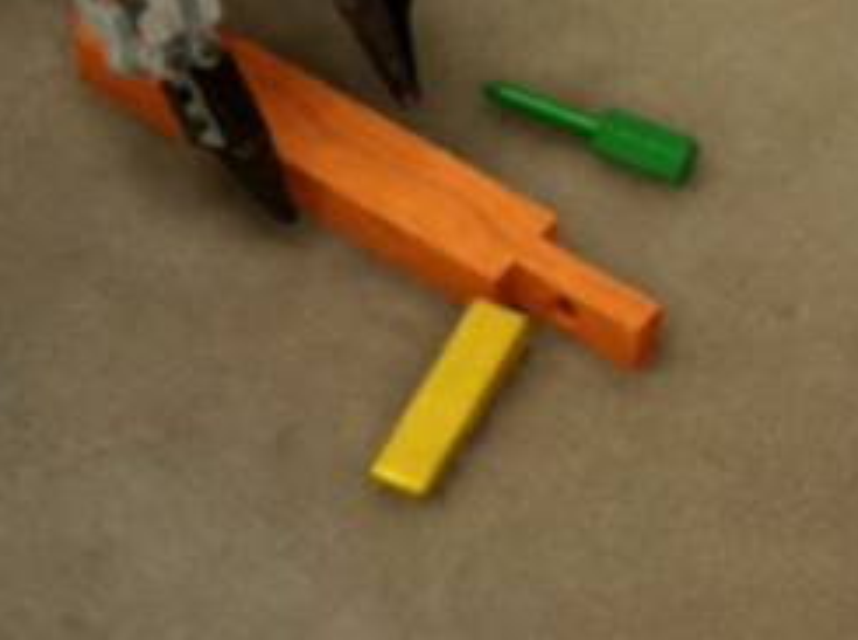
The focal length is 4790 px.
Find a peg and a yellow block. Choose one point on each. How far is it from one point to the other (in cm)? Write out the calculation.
Peg: at (670, 166), depth ~ 137.5 cm
Yellow block: at (478, 361), depth ~ 132.2 cm
Offset in the image plane ~ 7.5 cm
Depth offset = 137.5 - 132.2 = 5.3 cm
Distance = sqrt(offset in the image plane**2 + depth offset**2) = sqrt(7.5**2 + 5.3**2) = 9.2 cm
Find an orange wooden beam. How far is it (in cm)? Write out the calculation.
Position in the image: (436, 211)
Opposite edges: (391, 261), (451, 156)
Size in pixels = sqrt((451 - 391)**2 + (261 - 156)**2) = 121 px
True size ~ 3.4 cm
Distance = focal length * true size / size in pixels = 4790 * 3.4 / 121 = 134.6 cm
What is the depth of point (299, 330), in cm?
134.0
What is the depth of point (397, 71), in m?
1.374
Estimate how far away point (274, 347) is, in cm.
133.5
